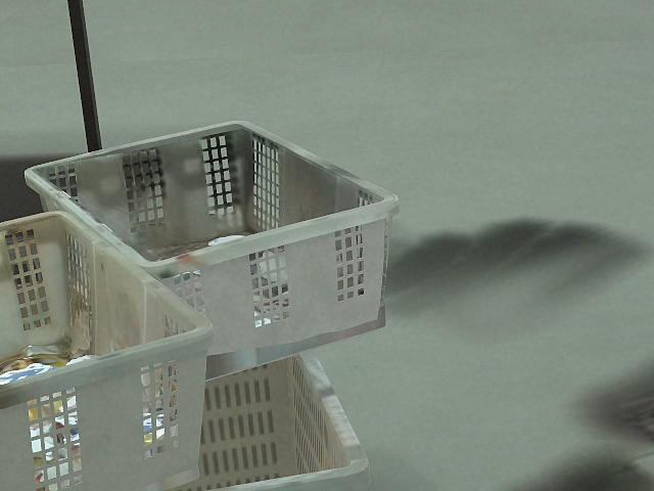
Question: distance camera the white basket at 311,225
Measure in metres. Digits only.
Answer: 1.79

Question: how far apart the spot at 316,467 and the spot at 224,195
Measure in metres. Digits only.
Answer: 0.55

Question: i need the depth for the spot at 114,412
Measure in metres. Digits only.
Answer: 1.52

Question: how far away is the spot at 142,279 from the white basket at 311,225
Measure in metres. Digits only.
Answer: 0.23

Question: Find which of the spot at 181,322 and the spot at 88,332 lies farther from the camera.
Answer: spot at 88,332

